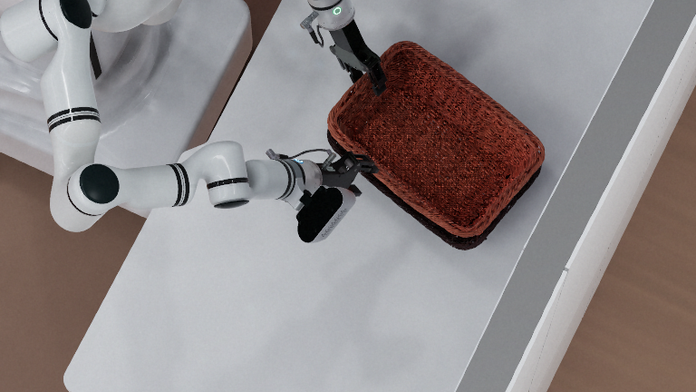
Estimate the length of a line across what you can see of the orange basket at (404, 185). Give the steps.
Physical span ≈ 29.4 cm
Edge pixels: (361, 77), (510, 201)
Span in pixels = sqrt((510 - 361)^2 + (201 - 77)^2) = 194 px
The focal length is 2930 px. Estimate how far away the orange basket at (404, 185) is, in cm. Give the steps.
Depth = focal length * physical span / span in pixels = 2930 * 29.4 / 194 = 444.0 cm
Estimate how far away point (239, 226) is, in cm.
450.9
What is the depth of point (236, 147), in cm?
404.6
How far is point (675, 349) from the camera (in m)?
5.24
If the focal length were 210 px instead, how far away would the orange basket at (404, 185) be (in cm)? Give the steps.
Depth = focal length * physical span / span in pixels = 210 * 29.4 / 194 = 31.8 cm
